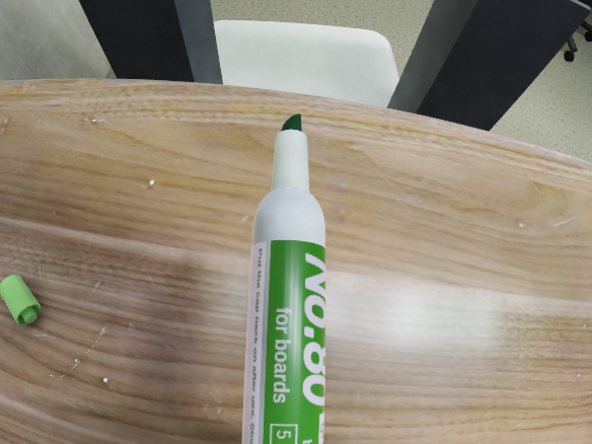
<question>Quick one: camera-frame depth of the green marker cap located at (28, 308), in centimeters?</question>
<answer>Approx. 17.1 centimeters</answer>
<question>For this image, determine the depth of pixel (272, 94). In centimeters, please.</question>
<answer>Approx. 23.3 centimeters</answer>
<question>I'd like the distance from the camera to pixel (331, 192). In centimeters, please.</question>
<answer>Approx. 21.4 centimeters</answer>
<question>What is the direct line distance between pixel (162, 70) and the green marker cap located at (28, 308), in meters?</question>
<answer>Approx. 0.483 meters</answer>
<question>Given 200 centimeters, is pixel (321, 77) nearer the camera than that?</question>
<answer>Yep</answer>
